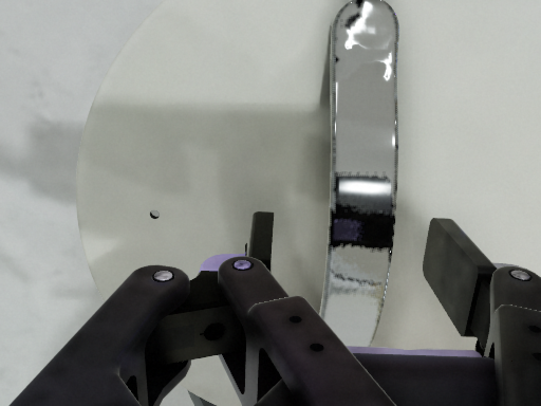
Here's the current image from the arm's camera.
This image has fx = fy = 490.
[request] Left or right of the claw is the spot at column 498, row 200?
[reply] Right, no doubt.
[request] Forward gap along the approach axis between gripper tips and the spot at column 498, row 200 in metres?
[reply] 0.023 metres from the fingertips.
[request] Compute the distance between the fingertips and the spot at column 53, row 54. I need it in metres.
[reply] 0.206 metres away.
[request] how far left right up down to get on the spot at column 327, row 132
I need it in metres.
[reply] Shift it 0.007 metres left and 0.030 metres up.
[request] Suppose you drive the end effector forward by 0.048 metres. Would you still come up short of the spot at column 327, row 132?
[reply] No.
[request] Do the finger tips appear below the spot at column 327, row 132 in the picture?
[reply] Yes.
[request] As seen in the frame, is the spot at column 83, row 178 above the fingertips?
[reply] Yes.
